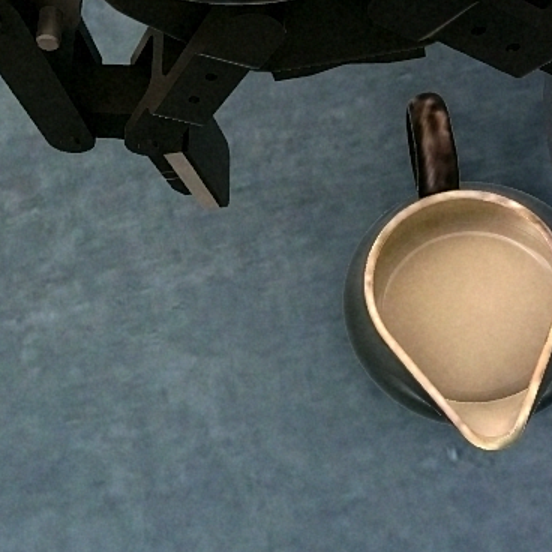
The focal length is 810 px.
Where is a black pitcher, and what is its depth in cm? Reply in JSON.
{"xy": [477, 354], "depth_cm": 31.3}
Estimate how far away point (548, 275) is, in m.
0.309
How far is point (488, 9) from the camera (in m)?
0.139
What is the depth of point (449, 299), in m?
0.321
